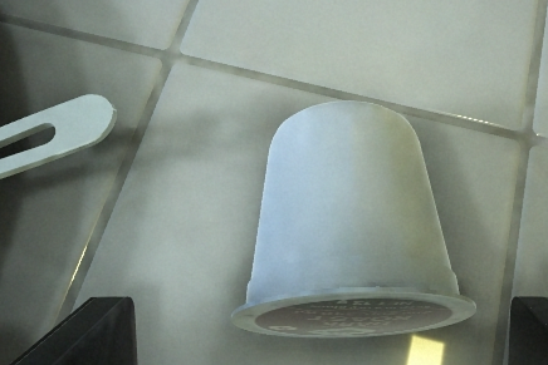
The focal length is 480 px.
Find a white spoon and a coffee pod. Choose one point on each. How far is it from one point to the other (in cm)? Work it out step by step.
White spoon: at (76, 121), depth ≈ 11.0 cm
Coffee pod: at (333, 183), depth ≈ 9.5 cm
Difference across the image ≈ 6.0 cm
Depth difference = 11.0 - 9.5 = 1.5 cm
Straight-line distance = √(difference across the image² + depth difference²) = √(6.0² + 1.5²) = 6.2 cm
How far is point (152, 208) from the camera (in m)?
0.134
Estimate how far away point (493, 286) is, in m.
0.127
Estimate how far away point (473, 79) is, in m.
0.147
